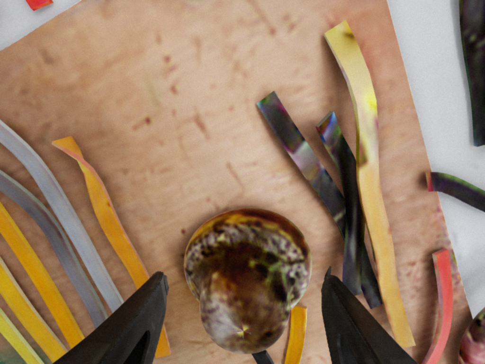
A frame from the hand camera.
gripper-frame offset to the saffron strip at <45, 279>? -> Left 11.1 cm, down 2.8 cm and forward 1.8 cm
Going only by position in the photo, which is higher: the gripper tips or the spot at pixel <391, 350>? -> The gripper tips
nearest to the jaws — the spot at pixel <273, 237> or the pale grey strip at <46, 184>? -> The spot at pixel <273, 237>
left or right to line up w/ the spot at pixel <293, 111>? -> Right
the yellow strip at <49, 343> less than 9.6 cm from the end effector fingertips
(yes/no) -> No
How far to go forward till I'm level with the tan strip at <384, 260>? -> 1.6 cm
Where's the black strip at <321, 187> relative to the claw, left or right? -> Right
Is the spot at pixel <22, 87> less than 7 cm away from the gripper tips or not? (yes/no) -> No
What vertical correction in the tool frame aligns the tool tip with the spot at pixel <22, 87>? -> Up 6.8 cm
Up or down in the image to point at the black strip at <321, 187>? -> Up
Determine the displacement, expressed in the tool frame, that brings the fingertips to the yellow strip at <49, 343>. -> Left 11.7 cm, down 7.0 cm and forward 0.5 cm
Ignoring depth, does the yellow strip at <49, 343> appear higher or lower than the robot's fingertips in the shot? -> Lower
